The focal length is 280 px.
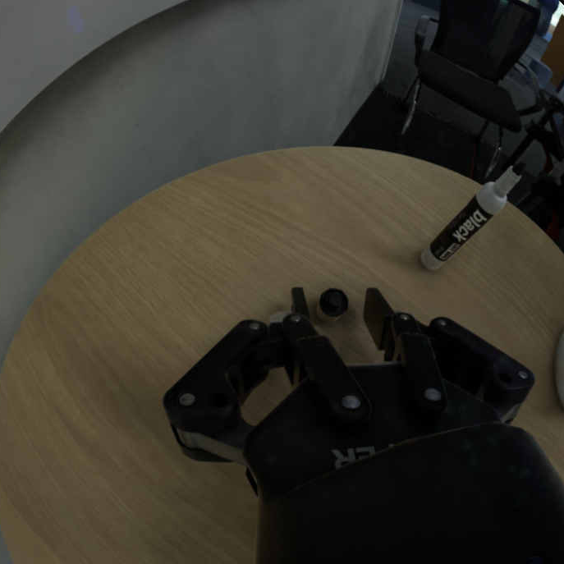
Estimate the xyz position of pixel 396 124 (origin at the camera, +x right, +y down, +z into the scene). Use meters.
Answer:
(0.606, -0.835, 1.241)

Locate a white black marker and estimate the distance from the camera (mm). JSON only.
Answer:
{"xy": [484, 212], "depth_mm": 126}

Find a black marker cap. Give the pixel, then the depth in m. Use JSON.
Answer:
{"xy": [326, 307], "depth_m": 0.171}

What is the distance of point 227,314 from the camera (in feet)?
0.623

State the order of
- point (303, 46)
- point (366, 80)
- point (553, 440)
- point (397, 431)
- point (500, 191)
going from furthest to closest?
point (366, 80) → point (303, 46) → point (553, 440) → point (500, 191) → point (397, 431)

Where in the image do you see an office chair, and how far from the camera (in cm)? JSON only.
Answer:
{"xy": [473, 79], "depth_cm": 84.7}

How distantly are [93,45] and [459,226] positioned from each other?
30.0 cm

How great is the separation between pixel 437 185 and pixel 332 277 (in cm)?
14.9

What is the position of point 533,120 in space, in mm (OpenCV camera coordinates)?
(536, -354, 358)

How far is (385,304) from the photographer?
140 mm

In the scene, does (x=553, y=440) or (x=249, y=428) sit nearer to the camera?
(x=249, y=428)

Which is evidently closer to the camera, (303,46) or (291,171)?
(291,171)

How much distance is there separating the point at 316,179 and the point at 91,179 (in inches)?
9.12

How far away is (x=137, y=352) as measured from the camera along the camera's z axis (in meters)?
0.180

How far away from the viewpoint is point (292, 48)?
0.429m

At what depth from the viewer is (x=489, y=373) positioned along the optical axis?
8.2 cm

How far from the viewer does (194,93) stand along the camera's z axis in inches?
11.99

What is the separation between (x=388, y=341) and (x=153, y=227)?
0.198 m

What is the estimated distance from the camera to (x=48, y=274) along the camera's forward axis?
0.759ft

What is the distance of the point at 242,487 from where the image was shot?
0.485 ft
